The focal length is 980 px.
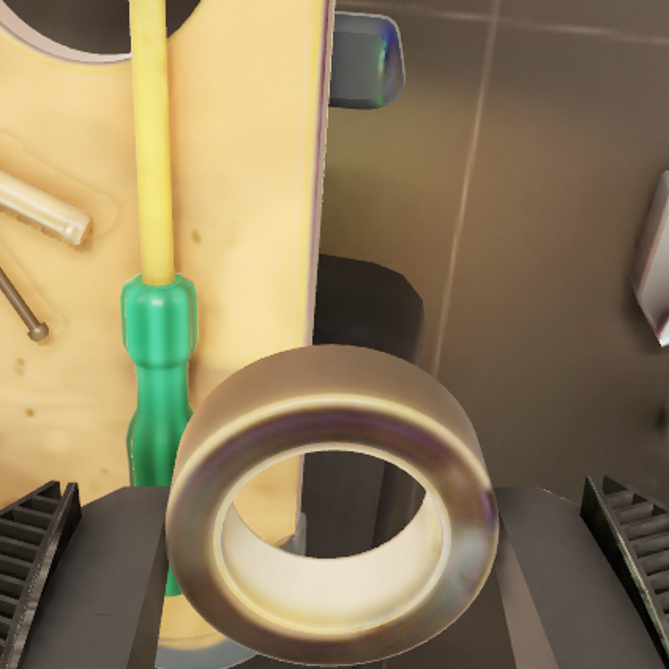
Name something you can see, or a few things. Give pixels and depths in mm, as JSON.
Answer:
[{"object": "cream flanged cylinder", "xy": [24, 202], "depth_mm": 286}, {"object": "tape roll", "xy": [245, 426], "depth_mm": 155}, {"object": "green handled screwdriver", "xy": [150, 434], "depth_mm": 303}]

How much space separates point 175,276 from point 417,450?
6.03 inches

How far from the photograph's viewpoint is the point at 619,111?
750 millimetres

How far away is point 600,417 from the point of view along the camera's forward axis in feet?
2.867

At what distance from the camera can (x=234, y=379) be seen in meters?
0.168

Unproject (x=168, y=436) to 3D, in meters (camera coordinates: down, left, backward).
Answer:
(0.031, 0.052, -0.303)

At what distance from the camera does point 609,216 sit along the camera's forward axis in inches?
31.08

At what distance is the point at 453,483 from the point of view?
0.528ft

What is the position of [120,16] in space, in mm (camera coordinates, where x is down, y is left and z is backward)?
(-258, 173, -778)

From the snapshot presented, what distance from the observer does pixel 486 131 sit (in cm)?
77.4

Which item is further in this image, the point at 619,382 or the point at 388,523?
the point at 619,382

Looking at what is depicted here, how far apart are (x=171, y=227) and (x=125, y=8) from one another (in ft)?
1.828

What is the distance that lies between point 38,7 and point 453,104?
1.142ft

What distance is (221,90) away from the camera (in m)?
0.272

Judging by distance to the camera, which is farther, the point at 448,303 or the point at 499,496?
the point at 448,303

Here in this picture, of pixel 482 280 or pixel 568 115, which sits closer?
pixel 568 115

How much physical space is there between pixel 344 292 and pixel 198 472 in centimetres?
50.9

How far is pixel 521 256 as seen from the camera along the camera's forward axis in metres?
0.817
